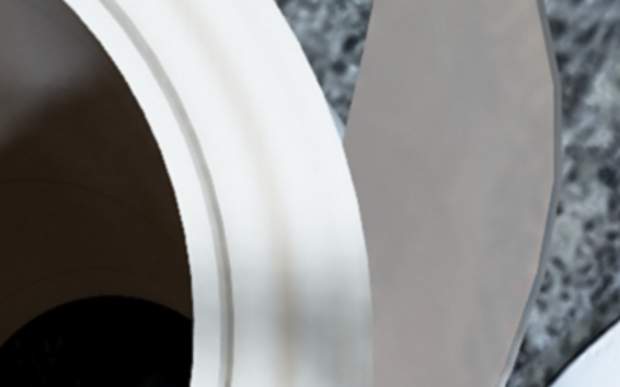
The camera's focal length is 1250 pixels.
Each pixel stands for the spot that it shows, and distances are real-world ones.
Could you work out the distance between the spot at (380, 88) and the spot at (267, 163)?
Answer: 52 mm
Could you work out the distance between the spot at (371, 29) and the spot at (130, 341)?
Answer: 216 mm
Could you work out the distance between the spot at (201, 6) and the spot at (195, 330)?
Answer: 26 mm
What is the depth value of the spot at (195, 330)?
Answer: 93 mm
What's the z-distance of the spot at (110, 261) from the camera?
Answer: 284 mm
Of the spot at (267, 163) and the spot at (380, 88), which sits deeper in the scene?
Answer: the spot at (380, 88)
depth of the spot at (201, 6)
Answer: 99 mm
